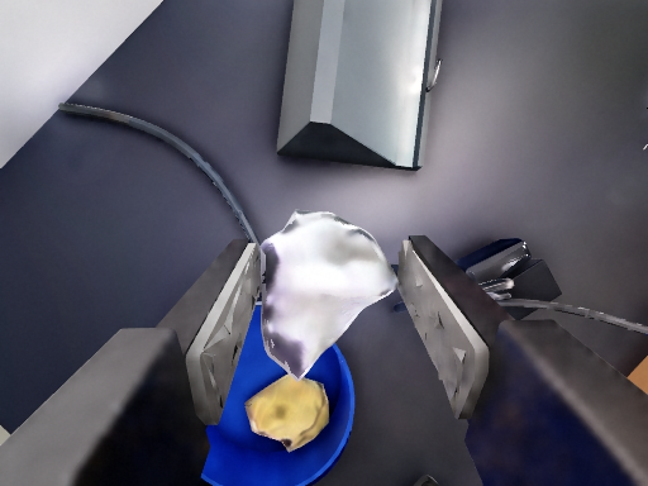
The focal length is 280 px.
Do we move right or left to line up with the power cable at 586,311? right
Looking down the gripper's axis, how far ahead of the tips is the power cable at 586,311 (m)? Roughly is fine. 0.02
